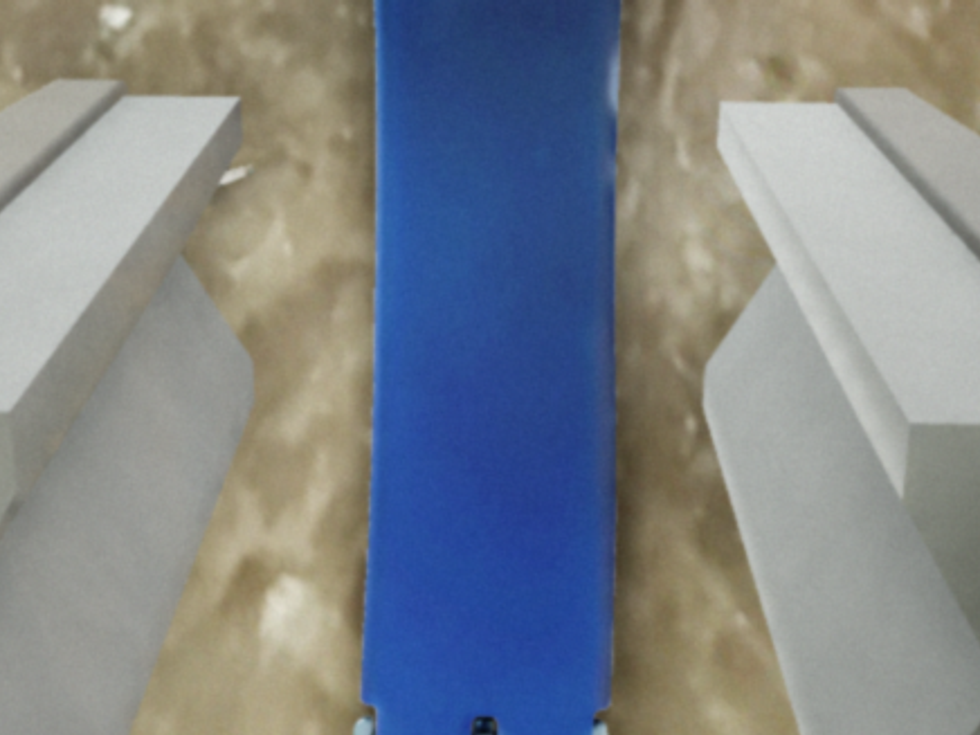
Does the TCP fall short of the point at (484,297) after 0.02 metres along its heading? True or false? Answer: false
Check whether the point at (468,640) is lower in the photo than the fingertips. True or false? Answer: true
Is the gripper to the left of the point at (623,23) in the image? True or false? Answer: true
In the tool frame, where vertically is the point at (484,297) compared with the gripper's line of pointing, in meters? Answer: 0.006 metres down
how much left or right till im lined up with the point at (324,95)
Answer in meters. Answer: 0.012 metres left
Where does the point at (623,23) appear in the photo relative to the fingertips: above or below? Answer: above
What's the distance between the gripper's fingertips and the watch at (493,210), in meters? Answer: 0.012 metres
